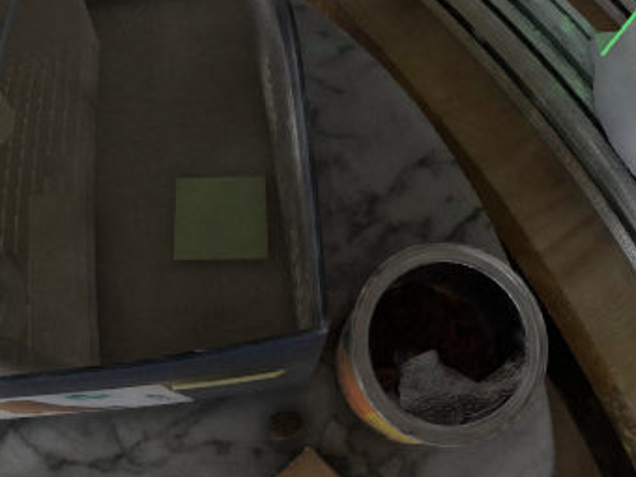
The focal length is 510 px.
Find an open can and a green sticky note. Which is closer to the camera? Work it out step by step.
Open can: at (461, 373), depth: about 23.3 cm
Green sticky note: at (208, 217), depth: about 27.2 cm
Compare the depths: 23.3 < 27.2
Answer: open can
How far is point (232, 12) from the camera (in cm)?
32.4
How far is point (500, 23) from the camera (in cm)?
31.8
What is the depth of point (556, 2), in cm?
33.5
